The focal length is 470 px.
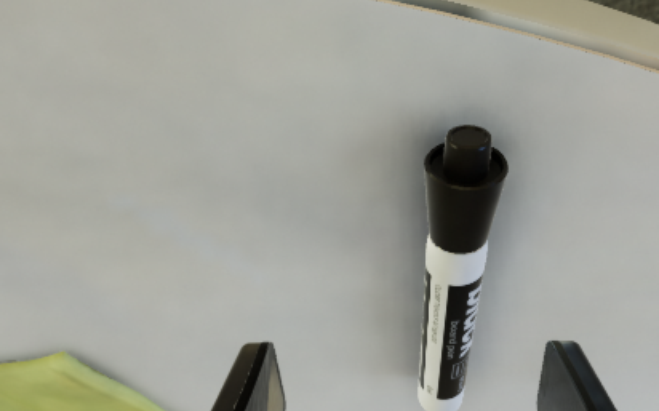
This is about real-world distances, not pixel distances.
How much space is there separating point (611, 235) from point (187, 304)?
0.138 meters

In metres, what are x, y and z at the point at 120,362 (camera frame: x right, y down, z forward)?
(-0.082, 0.064, 0.197)

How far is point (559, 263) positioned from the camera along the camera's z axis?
13.2cm

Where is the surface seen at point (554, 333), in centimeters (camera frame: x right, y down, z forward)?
(8.1, 4.6, 15.4)

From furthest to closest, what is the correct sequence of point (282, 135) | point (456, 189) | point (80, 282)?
point (80, 282)
point (282, 135)
point (456, 189)

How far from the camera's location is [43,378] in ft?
0.659

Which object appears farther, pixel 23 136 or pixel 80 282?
pixel 80 282

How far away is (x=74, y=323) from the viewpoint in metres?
0.182

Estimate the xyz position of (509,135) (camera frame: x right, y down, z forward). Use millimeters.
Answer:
(43, -17, 107)

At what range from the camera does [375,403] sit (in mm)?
200

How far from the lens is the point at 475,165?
3.81 inches

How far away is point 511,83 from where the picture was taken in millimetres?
100

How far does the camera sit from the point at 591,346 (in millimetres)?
156

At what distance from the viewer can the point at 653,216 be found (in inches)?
4.57

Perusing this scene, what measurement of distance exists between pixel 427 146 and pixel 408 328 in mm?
76

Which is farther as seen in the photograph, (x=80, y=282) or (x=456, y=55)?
(x=80, y=282)

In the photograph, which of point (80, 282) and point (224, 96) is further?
point (80, 282)

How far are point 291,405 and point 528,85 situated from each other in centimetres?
17.1

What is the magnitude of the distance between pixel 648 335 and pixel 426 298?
9.0 cm

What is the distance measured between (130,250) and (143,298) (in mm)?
24

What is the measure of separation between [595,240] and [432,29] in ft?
0.254

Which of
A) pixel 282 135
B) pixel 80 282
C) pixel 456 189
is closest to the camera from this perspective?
pixel 456 189

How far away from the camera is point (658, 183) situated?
0.109 metres
